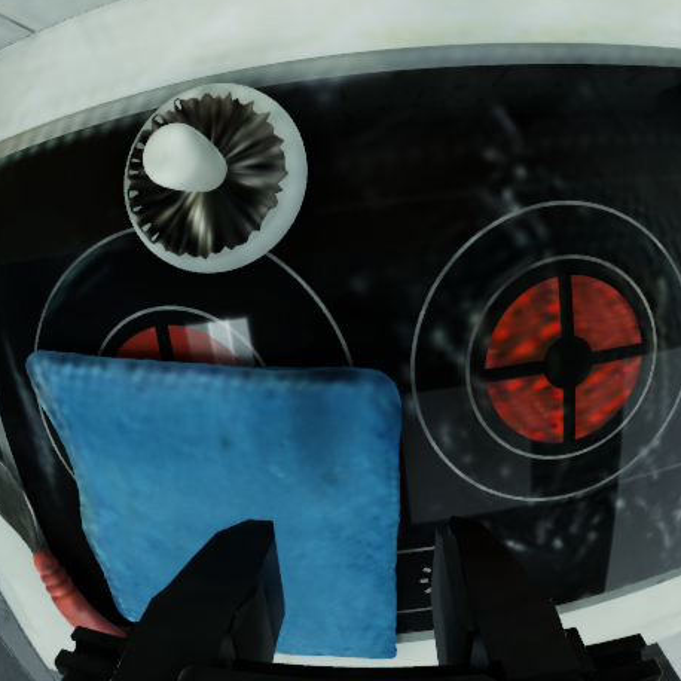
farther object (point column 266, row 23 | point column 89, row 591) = point column 89, row 591
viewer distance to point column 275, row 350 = 0.131 m
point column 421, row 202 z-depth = 0.120 m
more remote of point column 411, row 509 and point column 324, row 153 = point column 411, row 509
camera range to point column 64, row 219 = 0.127 m
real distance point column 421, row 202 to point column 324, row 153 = 0.028 m
